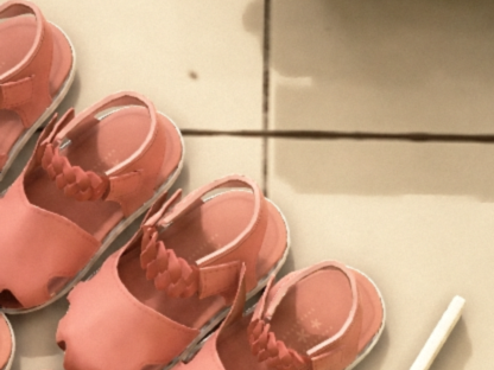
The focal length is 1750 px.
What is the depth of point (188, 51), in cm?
102.4
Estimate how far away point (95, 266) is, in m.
0.982
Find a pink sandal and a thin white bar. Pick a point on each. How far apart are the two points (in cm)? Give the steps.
Pink sandal: pixel (92, 174), depth ≈ 92.4 cm
Thin white bar: pixel (456, 304), depth ≈ 95.2 cm
Difference in the image plane ≈ 20.7 cm
Depth difference = 95.2 - 92.4 = 2.8 cm
Distance = sqrt(difference in the image plane^2 + depth difference^2) = sqrt(20.7^2 + 2.8^2) = 20.9 cm
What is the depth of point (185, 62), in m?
1.022
